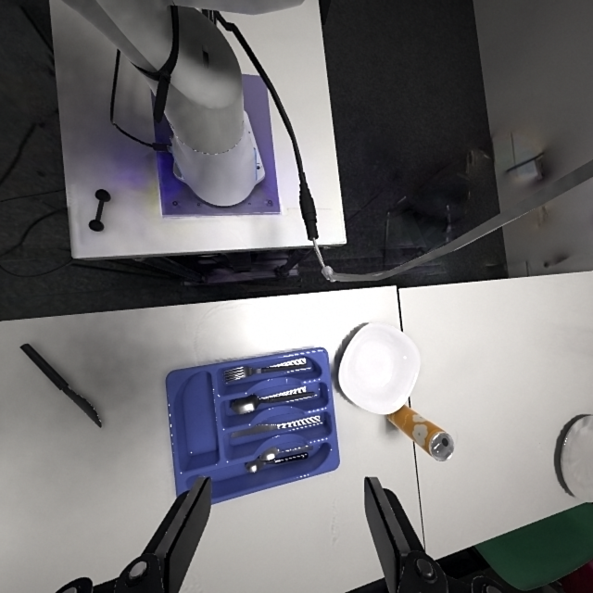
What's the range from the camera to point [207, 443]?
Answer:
0.471 m
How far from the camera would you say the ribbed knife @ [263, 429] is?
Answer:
0.492 m
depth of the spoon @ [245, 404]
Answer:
0.483 m
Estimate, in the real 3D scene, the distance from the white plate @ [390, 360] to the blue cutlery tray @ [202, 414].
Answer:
0.480 m
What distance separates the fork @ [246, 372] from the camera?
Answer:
0.488 m
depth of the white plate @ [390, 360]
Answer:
0.564 m
